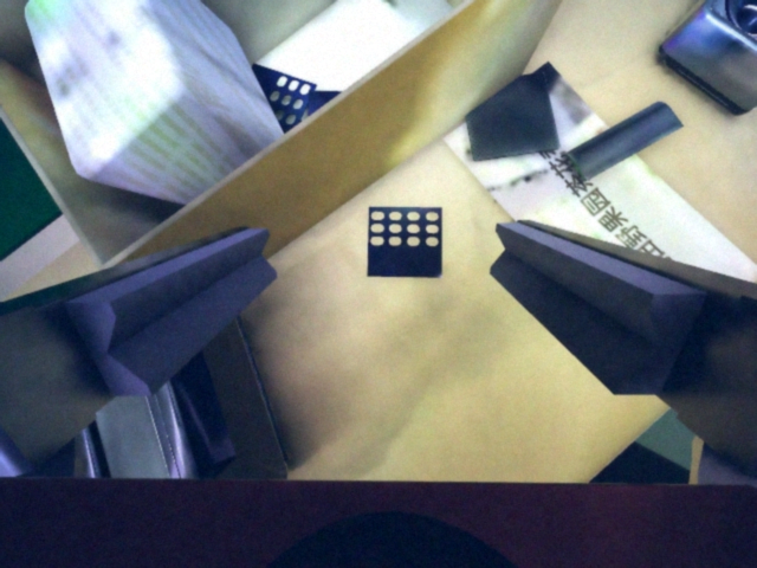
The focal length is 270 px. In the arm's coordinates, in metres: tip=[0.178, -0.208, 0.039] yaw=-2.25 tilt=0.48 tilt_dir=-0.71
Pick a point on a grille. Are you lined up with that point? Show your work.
Grille: pixel (524, 133)
Spot straight below the gripper: (382, 262)
Gap right in the picture ≈ 0.091 m
Gap up in the picture ≈ 0.081 m
Picture right, in the arm's axes = (cos(yaw), sin(yaw)) = (cos(-2.25), sin(-2.25)) = (-0.628, -0.778)
Picture up, in the arm's axes = (-sin(yaw), cos(yaw)) = (0.778, -0.628)
Move = gap right * picture right + gap up * picture up = 0.091 * (-0.628, -0.778) + 0.081 * (0.778, -0.628) = (0.006, -0.122) m
Target = tip + move = (0.178, -0.208) + (0.006, -0.122) = (0.184, -0.330) m
Length of the move = sqrt(0.006^2 + (-0.122)^2) = 0.122 m
Lined up (within 0.02 m)? 0.122 >= 0.02, so no
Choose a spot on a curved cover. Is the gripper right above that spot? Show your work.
Curved cover: pixel (632, 139)
Spot straight below the gripper: (382, 262)
Gap right in the picture ≈ 0.154 m
Gap up in the picture ≈ 0.073 m
Picture right, in the arm's axes = (cos(yaw), sin(yaw)) = (cos(-2.25), sin(-2.25)) = (-0.628, -0.778)
Picture up, in the arm's axes = (-sin(yaw), cos(yaw)) = (0.778, -0.628)
Move = gap right * picture right + gap up * picture up = 0.154 * (-0.628, -0.778) + 0.073 * (0.778, -0.628) = (-0.040, -0.166) m
Target = tip + move = (0.178, -0.208) + (-0.040, -0.166) = (0.138, -0.374) m
Length of the move = sqrt((-0.040)^2 + (-0.166)^2) = 0.171 m
Lined up (within 0.02 m)? 0.171 >= 0.02, so no
